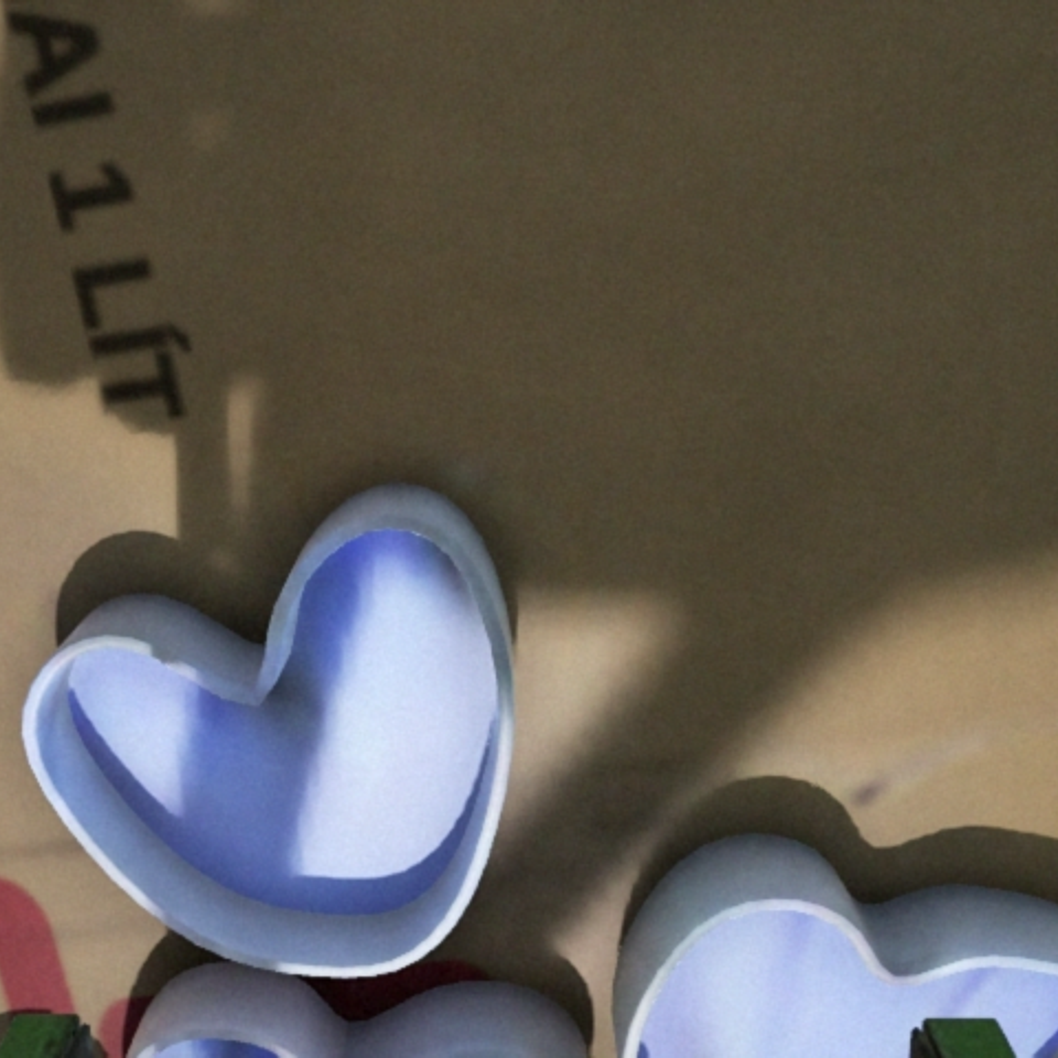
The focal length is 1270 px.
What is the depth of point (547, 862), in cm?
21.7
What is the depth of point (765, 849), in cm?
20.9
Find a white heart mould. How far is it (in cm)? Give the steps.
Pixel: (223, 748)
Opposite edges: (90, 855), (513, 673)
Span in the image = √((513 − 90)² + (855 − 673)²) = 460 px
Actual span ≈ 7.3 cm
Distance from the camera = focal length × actual span ÷ span in the image = 1270 × 7.3 ÷ 460 = 20.2 cm
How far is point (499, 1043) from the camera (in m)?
0.21
